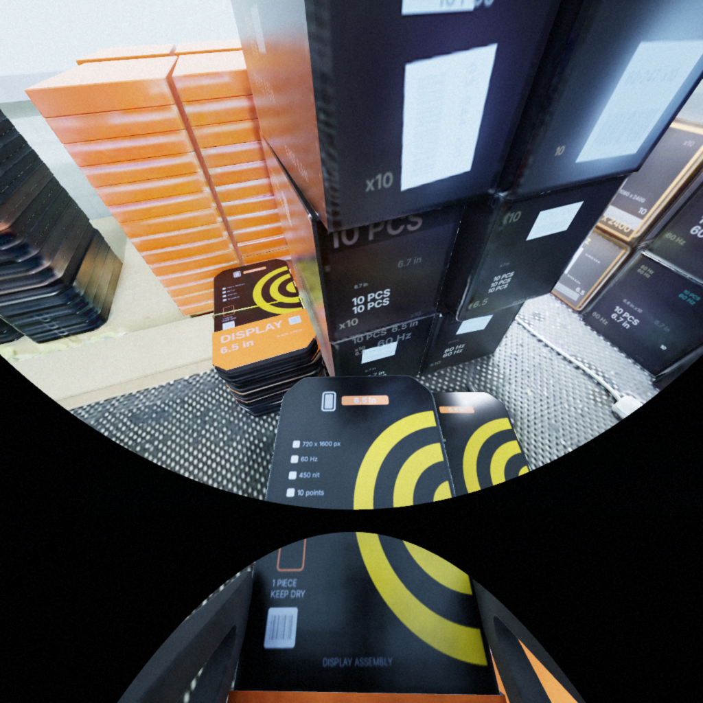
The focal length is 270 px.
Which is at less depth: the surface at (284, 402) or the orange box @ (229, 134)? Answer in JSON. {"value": "surface at (284, 402)"}
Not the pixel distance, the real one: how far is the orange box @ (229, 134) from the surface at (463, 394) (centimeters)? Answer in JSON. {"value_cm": 30.7}
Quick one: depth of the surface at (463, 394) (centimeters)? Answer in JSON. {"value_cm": 22.2}
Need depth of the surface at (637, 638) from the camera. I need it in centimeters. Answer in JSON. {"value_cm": 1.1}
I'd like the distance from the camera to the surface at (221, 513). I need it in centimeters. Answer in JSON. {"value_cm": 1.6}
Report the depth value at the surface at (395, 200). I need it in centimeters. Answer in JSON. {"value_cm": 12.2}
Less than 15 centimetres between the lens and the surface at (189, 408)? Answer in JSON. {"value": false}
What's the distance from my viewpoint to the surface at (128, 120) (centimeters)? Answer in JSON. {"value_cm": 21.7}
